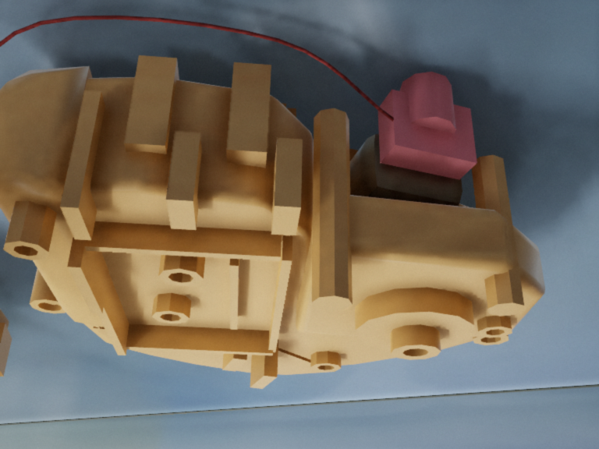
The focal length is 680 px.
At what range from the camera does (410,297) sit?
0.300 ft

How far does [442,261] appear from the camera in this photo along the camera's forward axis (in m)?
0.085

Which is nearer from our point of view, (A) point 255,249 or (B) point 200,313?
(A) point 255,249

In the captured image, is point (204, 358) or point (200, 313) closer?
point (200, 313)

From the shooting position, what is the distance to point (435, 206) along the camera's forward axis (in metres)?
0.088

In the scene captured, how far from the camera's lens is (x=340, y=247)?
3.20 inches

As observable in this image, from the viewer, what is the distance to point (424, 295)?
0.091 metres

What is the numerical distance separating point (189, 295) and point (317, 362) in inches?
1.37

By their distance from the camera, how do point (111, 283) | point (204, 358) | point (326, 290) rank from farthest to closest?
1. point (204, 358)
2. point (111, 283)
3. point (326, 290)

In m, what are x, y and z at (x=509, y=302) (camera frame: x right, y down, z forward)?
(0.026, 0.010, 0.085)

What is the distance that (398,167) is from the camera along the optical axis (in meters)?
0.092

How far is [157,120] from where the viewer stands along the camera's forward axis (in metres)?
0.082

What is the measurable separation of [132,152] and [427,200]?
0.129ft

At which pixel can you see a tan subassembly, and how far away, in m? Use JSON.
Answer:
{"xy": [288, 245], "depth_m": 0.089}

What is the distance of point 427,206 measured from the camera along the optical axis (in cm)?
8.8

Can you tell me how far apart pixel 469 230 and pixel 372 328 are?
0.066 ft

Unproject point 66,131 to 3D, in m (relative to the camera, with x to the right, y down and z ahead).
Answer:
(-0.028, -0.011, 0.083)

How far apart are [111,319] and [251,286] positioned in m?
0.022
